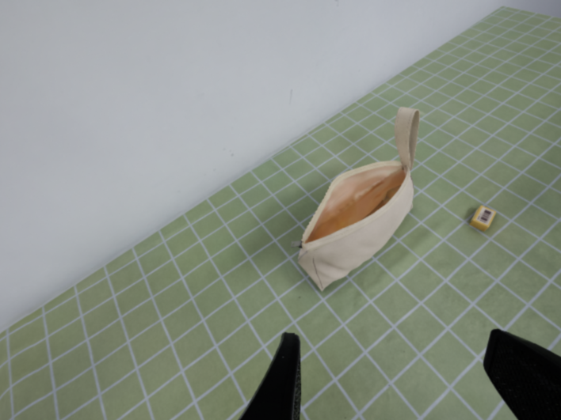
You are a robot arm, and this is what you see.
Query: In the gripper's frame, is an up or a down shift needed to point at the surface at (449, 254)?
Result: down
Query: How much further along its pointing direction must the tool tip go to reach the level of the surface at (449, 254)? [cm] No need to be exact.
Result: 25
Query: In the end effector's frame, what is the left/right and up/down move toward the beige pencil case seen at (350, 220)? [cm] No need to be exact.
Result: right 4, then down 3
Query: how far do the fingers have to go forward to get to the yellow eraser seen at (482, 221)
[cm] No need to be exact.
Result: 27
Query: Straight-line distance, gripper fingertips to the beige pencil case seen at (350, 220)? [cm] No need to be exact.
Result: 29
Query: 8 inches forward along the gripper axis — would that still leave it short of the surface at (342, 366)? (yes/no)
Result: no
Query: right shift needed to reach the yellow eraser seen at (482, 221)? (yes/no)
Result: yes
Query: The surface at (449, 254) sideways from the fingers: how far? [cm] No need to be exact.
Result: right 17
